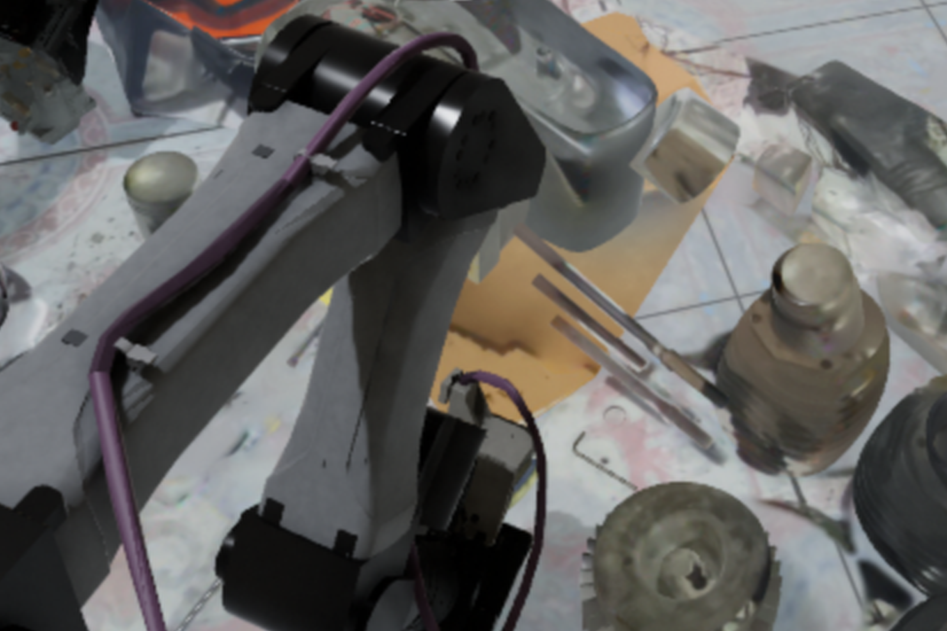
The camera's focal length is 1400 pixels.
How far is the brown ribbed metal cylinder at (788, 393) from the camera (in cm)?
104.5
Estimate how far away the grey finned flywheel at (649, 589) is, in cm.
92.9
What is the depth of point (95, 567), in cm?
43.9
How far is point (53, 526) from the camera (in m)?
0.411
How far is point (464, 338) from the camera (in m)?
1.093
